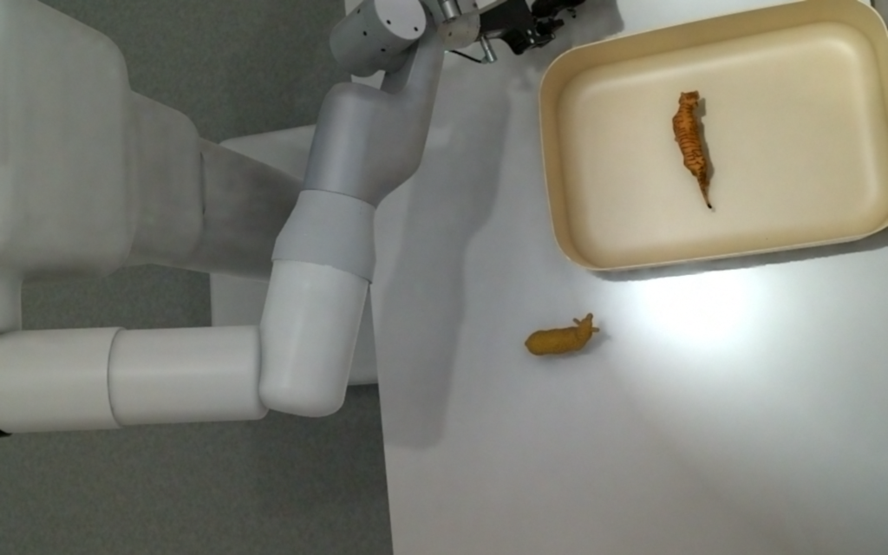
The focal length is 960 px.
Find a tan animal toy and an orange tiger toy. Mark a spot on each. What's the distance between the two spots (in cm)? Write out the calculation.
Tan animal toy: pixel (536, 340), depth ≈ 105.6 cm
Orange tiger toy: pixel (692, 148), depth ≈ 101.5 cm
Gap across the image ≈ 26.0 cm
Depth gap = 105.6 - 101.5 = 4.1 cm
Total distance = √(gap across the image² + depth gap²) = √(26.0² + 4.1²) = 26.3 cm
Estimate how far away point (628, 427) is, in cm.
106.8
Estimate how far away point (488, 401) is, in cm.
112.3
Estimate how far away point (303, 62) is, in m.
2.08
